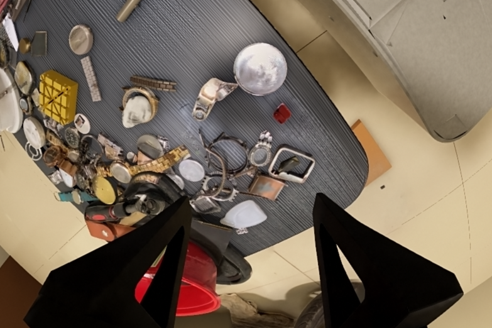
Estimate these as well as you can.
Please tell me whether the large silver disc at (x=261, y=76) or the white faced watch at (x=67, y=179) is farther from the camera. the white faced watch
how far the gold metal watch at (x=175, y=157) from the white faced watch at (x=67, y=179)
[cm] 18.0 cm
What depth would a depth sensor at the camera report for the gold metal watch at (x=175, y=157), in cm? 25.0 cm
How wide do my fingers need to spread to hold the large silver disc at (x=261, y=76), in cm? 4.5 cm
